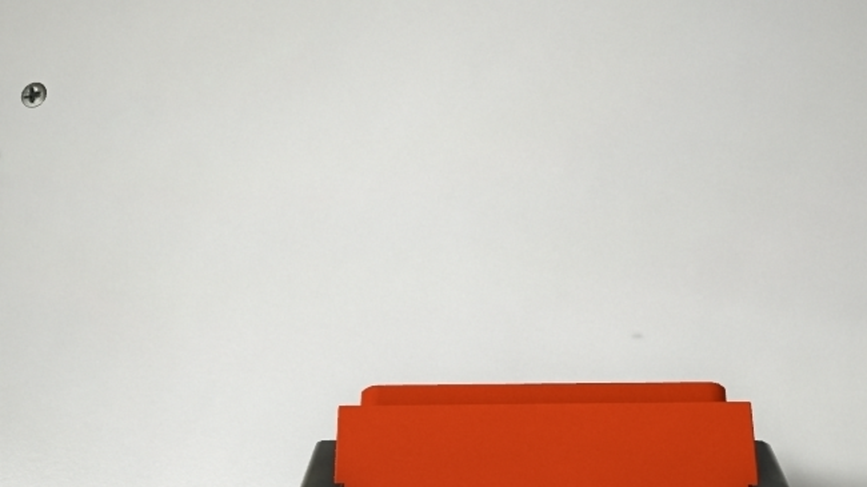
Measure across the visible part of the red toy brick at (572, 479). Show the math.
Real span ~ 6.4 cm
Edge pixels: (334, 482), (758, 478)
Apparent span = sqrt((758 - 334)**2 + (482 - 478)**2) = 424 px
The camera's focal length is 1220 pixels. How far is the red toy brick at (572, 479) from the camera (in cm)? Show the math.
Distance = focal length * real span / apparent span = 1220 * 6.4 / 424 = 18.4 cm
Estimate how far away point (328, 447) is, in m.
0.195
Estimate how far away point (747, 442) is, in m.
0.186
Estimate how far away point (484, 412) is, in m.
0.188
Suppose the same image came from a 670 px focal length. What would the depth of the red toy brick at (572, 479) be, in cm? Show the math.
Distance = focal length * real span / apparent span = 670 * 6.4 / 424 = 10.1 cm
